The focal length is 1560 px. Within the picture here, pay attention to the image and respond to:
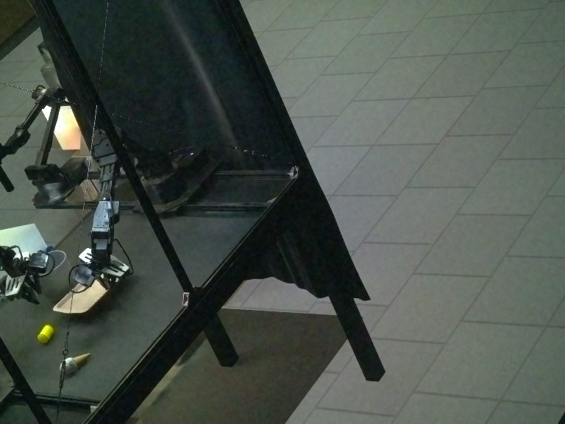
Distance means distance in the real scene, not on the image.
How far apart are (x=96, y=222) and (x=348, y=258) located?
0.904m

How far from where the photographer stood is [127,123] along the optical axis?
16.440 ft

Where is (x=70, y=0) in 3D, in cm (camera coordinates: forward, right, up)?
(480.0, -65.6, 65.3)

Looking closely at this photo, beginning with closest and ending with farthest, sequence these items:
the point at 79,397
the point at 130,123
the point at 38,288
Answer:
the point at 79,397, the point at 38,288, the point at 130,123

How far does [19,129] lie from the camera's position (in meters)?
4.992

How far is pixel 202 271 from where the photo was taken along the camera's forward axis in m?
4.391

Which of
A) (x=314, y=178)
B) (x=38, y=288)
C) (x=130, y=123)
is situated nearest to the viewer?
(x=38, y=288)

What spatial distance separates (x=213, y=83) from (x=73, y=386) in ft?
3.408

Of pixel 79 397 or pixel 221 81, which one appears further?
pixel 221 81

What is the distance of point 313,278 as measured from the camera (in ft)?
16.258

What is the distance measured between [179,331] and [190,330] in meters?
0.081

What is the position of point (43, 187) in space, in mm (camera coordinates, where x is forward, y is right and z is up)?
(5091, -782, 81)

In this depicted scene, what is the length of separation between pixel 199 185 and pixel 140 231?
22.9cm

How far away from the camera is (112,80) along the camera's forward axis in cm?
493.5

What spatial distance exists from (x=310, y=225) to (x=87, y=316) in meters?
0.733

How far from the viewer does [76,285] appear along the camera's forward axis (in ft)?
14.849

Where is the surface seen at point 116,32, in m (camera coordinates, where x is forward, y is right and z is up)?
(4.829, -0.516, 0.557)

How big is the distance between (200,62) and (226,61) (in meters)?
0.131

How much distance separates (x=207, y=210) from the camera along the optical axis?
4.683 metres

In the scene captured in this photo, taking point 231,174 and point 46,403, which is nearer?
point 46,403

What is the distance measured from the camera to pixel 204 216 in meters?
4.666

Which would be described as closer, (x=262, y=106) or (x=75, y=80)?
(x=262, y=106)

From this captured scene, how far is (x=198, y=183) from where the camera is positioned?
4.788 m
